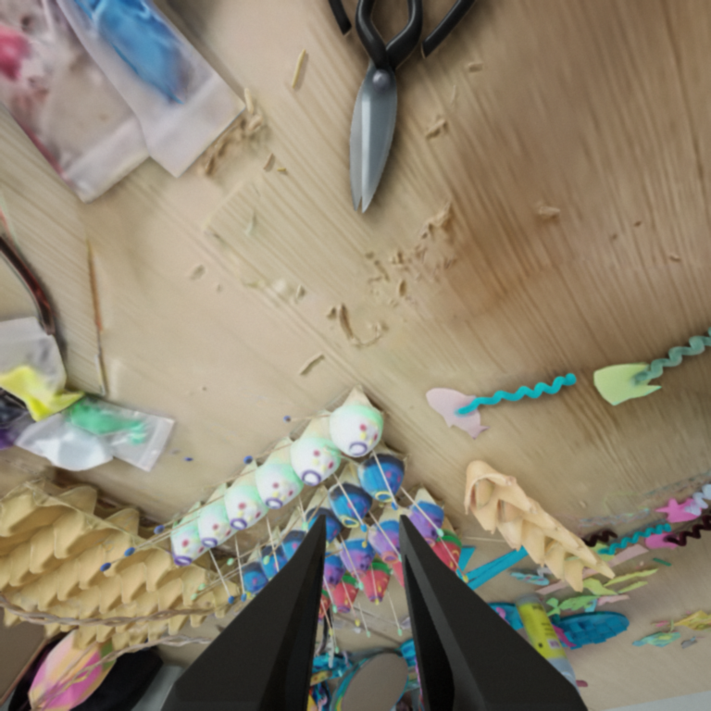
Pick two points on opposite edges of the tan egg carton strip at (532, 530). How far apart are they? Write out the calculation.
True size ≈ 5.0 cm
Edges: (516, 550), (547, 513)
Size in the image = √((547 − 516)² + (550 − 513)²) = 48 px
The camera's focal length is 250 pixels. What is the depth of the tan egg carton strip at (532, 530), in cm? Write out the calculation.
Depth = focal length × true size ÷ size in the image = 250 × 5.0 ÷ 48 = 26.0 cm
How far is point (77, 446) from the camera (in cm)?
22.0
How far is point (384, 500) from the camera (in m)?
0.223
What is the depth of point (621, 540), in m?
0.333
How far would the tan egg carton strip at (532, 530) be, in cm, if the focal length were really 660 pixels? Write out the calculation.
Depth = focal length × true size ÷ size in the image = 660 × 5.0 ÷ 48 = 68.8 cm
